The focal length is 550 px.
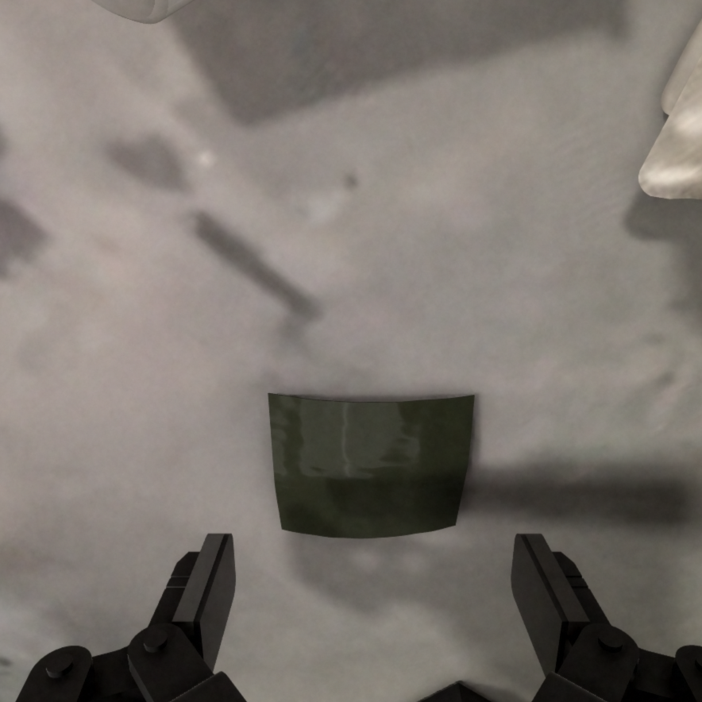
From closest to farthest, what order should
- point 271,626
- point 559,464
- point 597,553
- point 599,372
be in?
point 599,372, point 559,464, point 597,553, point 271,626

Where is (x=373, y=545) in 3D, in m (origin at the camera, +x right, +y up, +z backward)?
(0.010, -0.083, -0.235)

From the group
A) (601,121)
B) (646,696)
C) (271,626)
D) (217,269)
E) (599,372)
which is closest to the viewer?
(646,696)

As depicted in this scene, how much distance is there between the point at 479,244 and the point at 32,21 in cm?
13.0

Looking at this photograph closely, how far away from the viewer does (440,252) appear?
0.167 metres

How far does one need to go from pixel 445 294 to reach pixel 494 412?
5.2 cm

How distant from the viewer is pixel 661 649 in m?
0.276

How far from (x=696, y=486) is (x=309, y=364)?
6.36 inches

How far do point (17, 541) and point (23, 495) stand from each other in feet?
0.096

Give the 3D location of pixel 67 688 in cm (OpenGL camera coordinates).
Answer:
(-5.7, -6.8, -11.1)

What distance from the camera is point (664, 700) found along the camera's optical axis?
0.115 m

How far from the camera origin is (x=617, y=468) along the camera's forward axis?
212 millimetres

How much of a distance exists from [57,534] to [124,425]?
71 mm

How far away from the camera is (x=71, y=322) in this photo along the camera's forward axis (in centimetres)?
17.8

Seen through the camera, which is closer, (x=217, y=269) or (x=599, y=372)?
(x=217, y=269)

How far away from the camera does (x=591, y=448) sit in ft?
0.680

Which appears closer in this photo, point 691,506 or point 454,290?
point 454,290

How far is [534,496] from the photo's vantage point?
0.220m

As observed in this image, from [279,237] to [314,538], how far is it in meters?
0.132

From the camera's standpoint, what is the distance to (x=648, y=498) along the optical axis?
221 millimetres

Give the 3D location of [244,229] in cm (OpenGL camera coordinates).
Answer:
(-3.1, 3.6, -16.2)

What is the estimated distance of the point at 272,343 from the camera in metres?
0.183

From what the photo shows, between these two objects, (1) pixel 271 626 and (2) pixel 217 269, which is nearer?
(2) pixel 217 269
